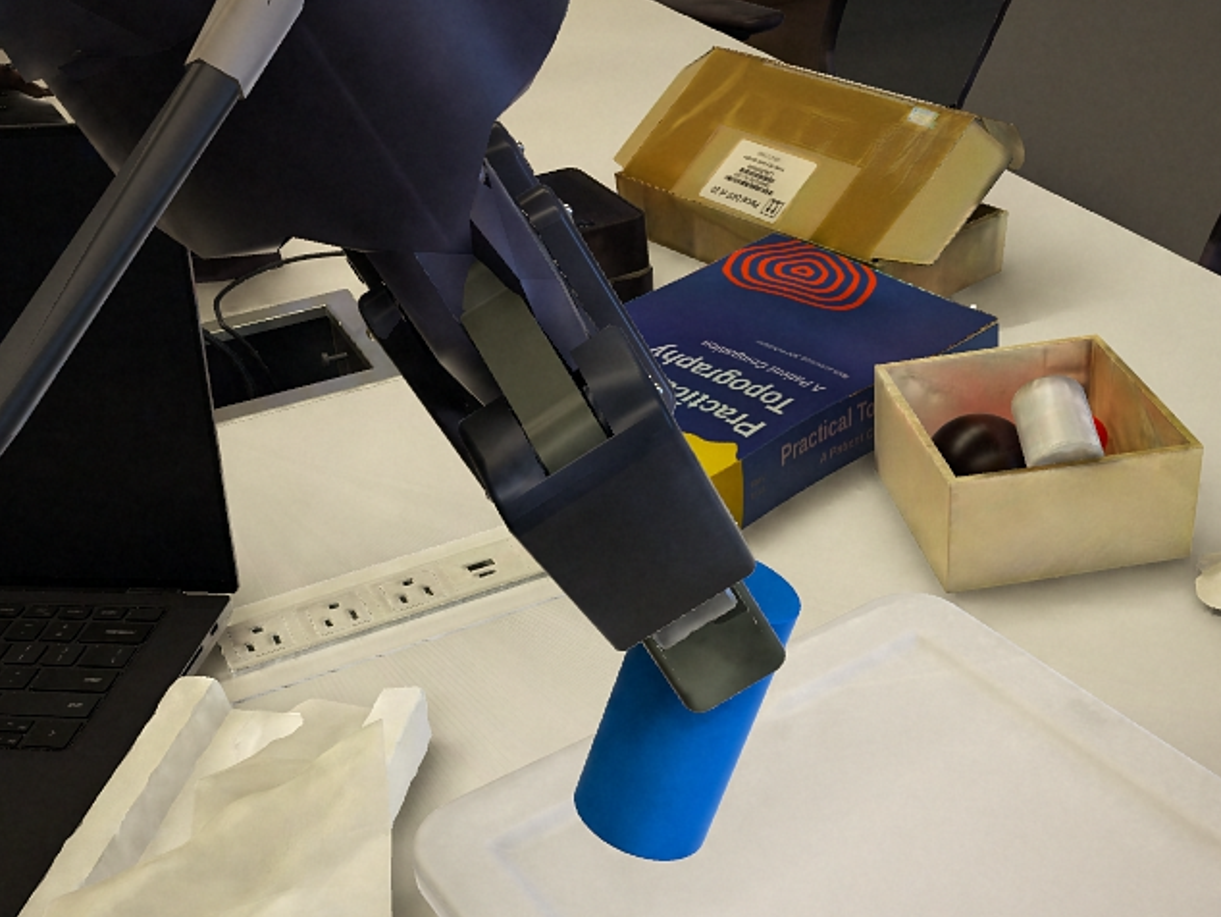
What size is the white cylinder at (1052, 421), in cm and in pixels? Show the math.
Real size ≈ 3.4 cm
Endpoints: (1017, 431), (1089, 411)
Apparent size = √((1089 − 1017)² + (431 − 411)²) = 75 px
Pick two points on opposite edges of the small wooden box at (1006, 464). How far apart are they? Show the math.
Real size ≈ 15.7 cm
Endpoints: (882, 483), (1195, 437)
Apparent size = √((1195 − 882)² + (483 − 437)²) = 316 px
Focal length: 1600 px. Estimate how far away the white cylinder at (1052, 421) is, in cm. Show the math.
Distance from the camera = focal length × real size ÷ apparent size = 1600 × 3.4 ÷ 75 = 72.5 cm
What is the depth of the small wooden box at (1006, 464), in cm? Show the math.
Distance from the camera = focal length × real size ÷ apparent size = 1600 × 15.7 ÷ 316 = 79.5 cm
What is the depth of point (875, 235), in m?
0.996
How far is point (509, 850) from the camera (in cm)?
45.6
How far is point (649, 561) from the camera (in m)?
0.239
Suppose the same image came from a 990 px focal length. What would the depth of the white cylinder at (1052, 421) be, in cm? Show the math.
Distance from the camera = focal length × real size ÷ apparent size = 990 × 3.4 ÷ 75 = 44.9 cm
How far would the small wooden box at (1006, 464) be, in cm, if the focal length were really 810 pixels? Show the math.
Distance from the camera = focal length × real size ÷ apparent size = 810 × 15.7 ÷ 316 = 40.2 cm
